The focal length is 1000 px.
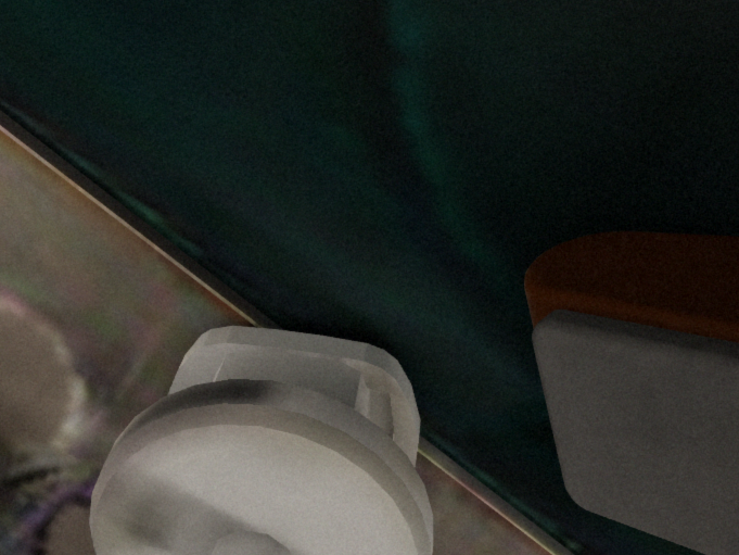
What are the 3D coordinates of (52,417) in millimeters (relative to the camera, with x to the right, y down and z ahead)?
(-43, 19, 134)

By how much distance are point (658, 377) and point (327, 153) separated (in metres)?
0.045

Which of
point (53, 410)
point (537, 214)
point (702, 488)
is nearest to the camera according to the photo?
point (702, 488)

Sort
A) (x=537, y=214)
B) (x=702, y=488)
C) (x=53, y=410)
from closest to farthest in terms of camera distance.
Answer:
(x=702, y=488) → (x=537, y=214) → (x=53, y=410)

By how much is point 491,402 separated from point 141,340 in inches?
1.75

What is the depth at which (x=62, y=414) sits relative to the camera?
13.4 cm

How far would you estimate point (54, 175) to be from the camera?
115mm

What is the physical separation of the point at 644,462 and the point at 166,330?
5.9 cm

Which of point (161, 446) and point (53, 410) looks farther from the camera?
point (53, 410)

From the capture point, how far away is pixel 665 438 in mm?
92

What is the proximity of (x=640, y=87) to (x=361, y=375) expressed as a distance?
4.4 cm

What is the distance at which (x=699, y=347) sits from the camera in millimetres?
86

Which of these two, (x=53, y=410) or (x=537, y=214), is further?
(x=53, y=410)

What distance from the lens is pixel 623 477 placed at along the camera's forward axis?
0.323 ft

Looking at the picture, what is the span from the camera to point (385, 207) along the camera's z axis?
0.115 metres

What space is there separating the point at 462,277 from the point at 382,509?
3.2 cm

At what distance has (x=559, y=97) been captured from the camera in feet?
0.347

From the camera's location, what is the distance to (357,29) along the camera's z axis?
0.345ft

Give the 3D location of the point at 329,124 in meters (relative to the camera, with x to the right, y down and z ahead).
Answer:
(-0.004, -0.017, 0.111)

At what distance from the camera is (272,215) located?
118 millimetres

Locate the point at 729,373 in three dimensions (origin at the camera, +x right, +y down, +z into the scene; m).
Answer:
(0.029, 0.008, 0.083)

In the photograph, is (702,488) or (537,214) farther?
(537,214)
